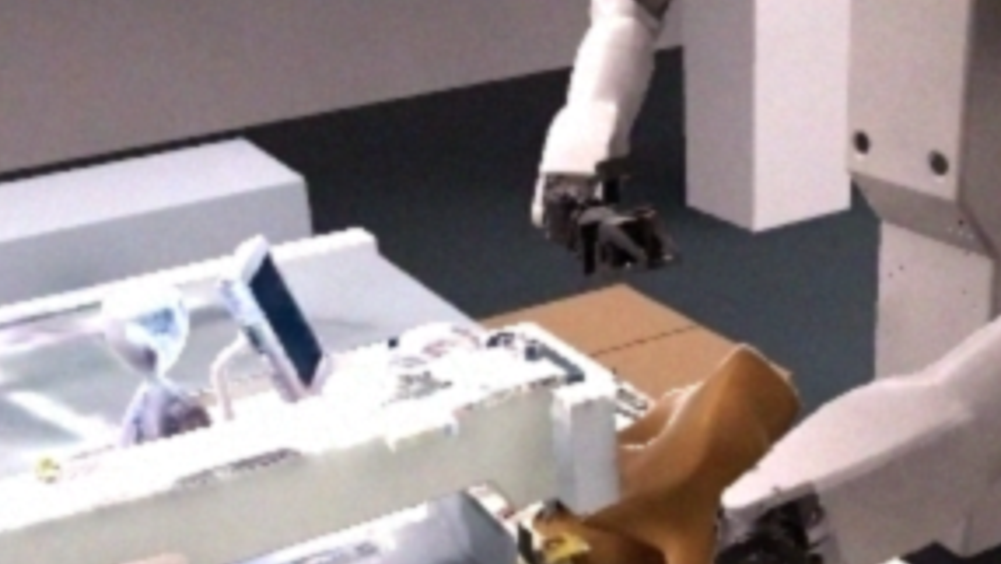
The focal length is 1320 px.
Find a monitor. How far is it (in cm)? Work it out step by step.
Position in the image: (292, 376)
Endpoints: (238, 250), (277, 391)
Size in the image = √((277 - 238)² + (391 - 250)²) = 146 px
Actual size ≈ 18.4 cm
Depth = focal length · actual size / size in the image = 1320 · 18.4 / 146 = 166.4 cm
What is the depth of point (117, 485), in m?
1.163
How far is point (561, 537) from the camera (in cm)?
146.7
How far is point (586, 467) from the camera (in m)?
1.294
